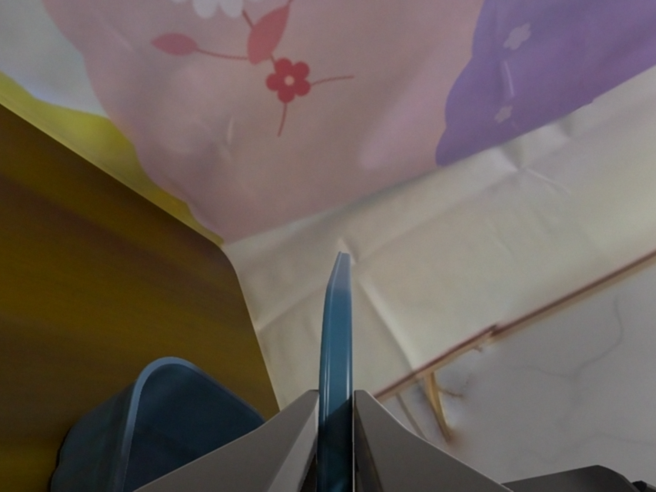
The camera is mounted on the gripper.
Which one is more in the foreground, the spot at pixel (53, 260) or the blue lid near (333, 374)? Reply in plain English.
The blue lid near (333, 374) is closer.
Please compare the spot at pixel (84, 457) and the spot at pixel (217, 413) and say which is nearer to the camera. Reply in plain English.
Looks like the spot at pixel (84, 457).
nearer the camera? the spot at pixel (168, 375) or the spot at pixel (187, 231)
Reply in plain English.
It looks like the spot at pixel (168, 375) is nearer.
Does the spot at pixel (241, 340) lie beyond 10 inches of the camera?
Yes.
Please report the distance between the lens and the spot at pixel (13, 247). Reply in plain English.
Around 12.3 inches.
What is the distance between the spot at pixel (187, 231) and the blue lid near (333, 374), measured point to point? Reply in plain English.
20.4 inches
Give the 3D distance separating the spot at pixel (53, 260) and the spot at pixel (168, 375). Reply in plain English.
Roughly 5.3 inches.
